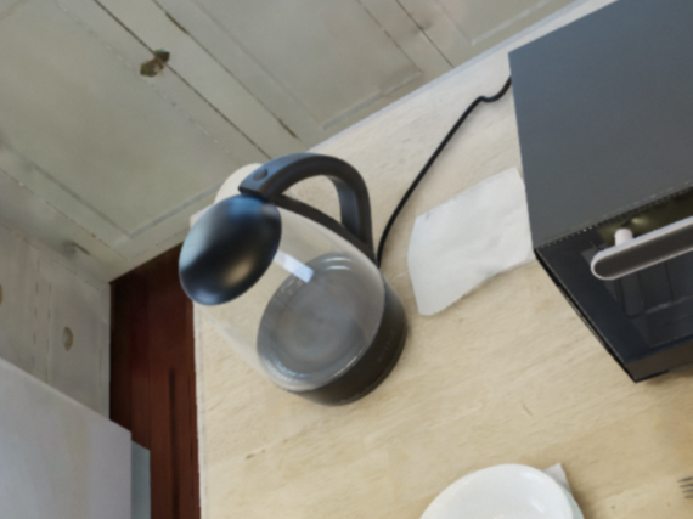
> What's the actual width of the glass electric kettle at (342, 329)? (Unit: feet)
0.7 feet
